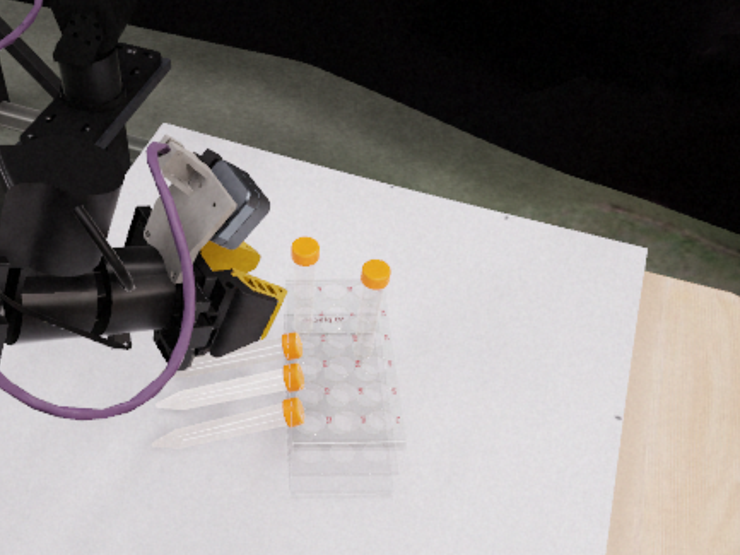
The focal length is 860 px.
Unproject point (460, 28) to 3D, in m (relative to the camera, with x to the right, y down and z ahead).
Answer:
(0.158, -0.449, 1.604)

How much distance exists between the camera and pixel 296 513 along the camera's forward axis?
24.20 inches

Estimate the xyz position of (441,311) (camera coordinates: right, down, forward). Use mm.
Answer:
(61, 31, 761)

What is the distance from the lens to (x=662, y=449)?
0.71 metres

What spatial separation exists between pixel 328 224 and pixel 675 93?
2.983 feet

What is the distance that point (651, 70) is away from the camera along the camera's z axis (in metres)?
1.50

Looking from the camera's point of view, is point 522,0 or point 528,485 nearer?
point 528,485

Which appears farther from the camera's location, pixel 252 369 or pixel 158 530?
pixel 252 369

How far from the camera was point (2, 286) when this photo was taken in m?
0.45

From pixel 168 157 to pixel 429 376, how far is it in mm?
304

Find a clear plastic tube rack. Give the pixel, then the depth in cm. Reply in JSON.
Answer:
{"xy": [347, 398], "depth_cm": 68.2}

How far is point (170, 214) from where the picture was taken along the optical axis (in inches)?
18.03

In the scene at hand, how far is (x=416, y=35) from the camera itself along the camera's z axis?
1662 millimetres

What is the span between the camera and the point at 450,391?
0.70m

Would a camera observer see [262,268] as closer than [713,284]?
Yes

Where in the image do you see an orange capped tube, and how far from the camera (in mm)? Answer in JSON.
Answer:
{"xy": [262, 422], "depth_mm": 617}

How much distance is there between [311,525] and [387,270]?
7.53 inches

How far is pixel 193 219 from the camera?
0.52m

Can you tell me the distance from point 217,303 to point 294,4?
1321mm
